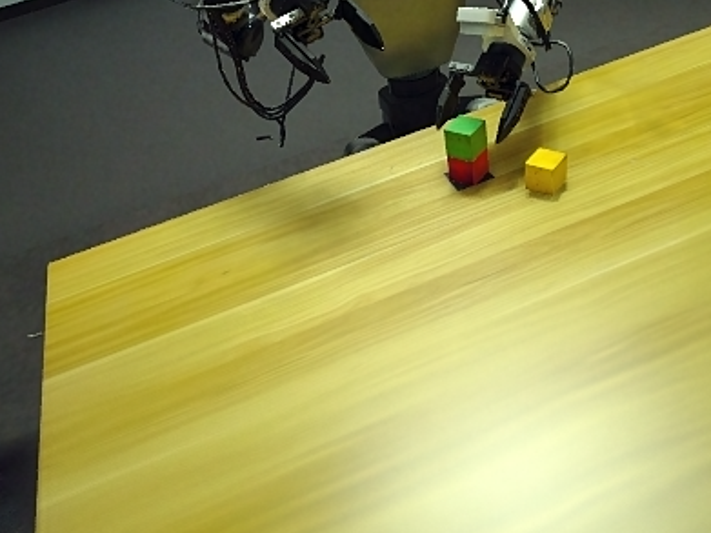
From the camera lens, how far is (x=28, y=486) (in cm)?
159.9

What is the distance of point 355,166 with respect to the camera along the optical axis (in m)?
0.94

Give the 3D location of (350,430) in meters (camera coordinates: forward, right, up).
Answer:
(0.605, -0.005, -0.156)

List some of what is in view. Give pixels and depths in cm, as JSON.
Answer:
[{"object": "yellow block", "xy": [553, 170], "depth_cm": 77.8}, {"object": "green block", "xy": [470, 139], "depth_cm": 79.8}, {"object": "red block", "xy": [459, 171], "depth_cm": 85.0}]

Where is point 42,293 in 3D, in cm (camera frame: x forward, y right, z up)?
(218.4, -104.7, -9.3)

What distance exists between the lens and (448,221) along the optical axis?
80.8cm

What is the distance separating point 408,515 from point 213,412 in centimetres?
23.5

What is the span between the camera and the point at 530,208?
0.79 metres

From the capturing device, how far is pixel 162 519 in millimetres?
576

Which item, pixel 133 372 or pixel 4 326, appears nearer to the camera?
pixel 133 372

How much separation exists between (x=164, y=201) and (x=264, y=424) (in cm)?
198.6

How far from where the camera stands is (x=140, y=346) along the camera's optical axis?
75.1cm

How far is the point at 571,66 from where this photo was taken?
2.573 feet

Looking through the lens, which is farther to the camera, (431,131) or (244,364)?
(431,131)

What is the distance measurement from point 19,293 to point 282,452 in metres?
1.93

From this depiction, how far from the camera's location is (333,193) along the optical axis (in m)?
0.90

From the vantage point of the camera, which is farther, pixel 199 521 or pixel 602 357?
pixel 602 357

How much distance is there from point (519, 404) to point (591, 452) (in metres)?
0.08
